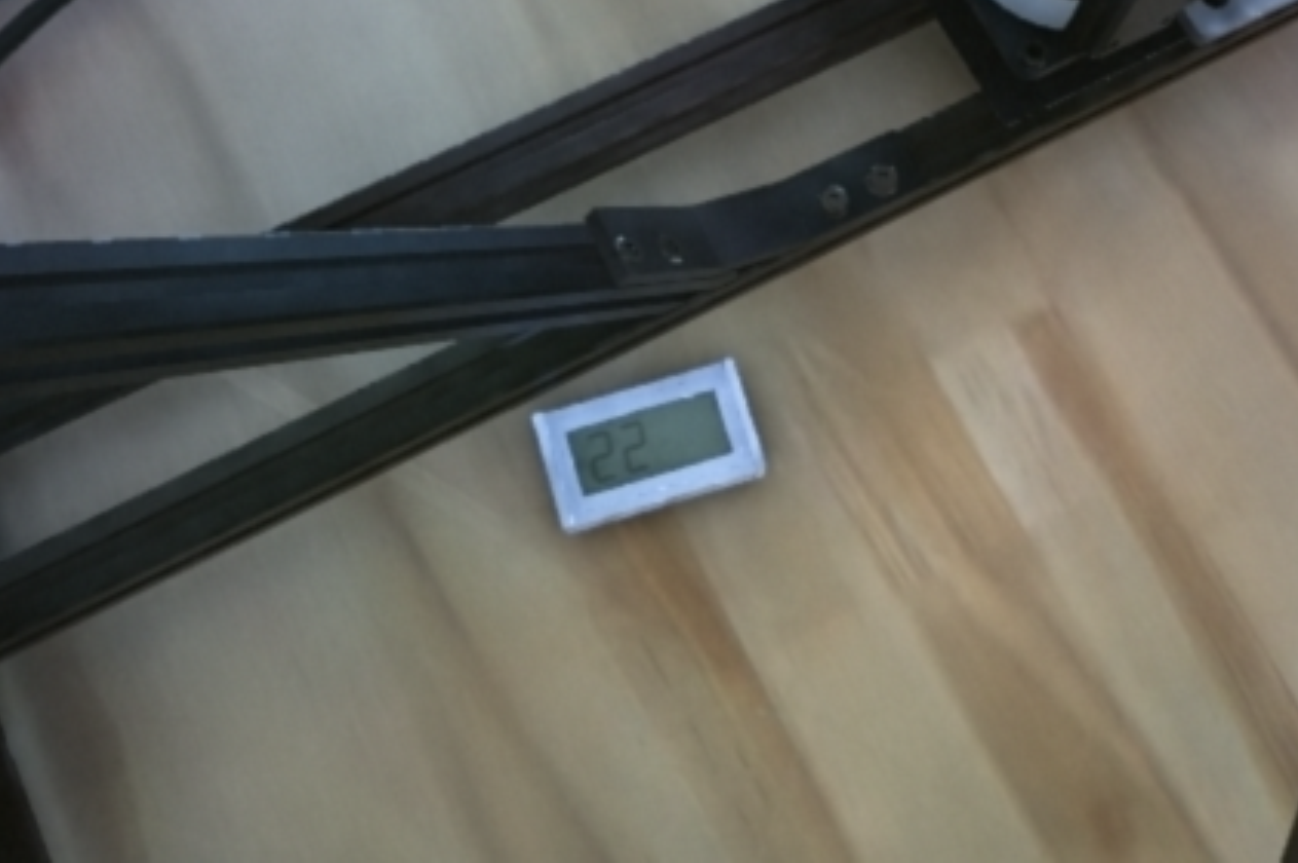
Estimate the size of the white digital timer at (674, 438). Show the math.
Real span ≈ 5.8 cm
Edges: (549, 475), (749, 417)
Span in the image = √((749 − 549)² + (475 − 417)²) = 208 px
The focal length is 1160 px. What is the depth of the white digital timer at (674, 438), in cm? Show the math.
Distance from the camera = focal length × real span ÷ span in the image = 1160 × 5.8 ÷ 208 = 32.3 cm
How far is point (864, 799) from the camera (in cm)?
31.6
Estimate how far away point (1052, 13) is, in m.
0.320
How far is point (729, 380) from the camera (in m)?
0.328
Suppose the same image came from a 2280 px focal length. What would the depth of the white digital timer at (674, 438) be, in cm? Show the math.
Distance from the camera = focal length × real span ÷ span in the image = 2280 × 5.8 ÷ 208 = 63.6 cm
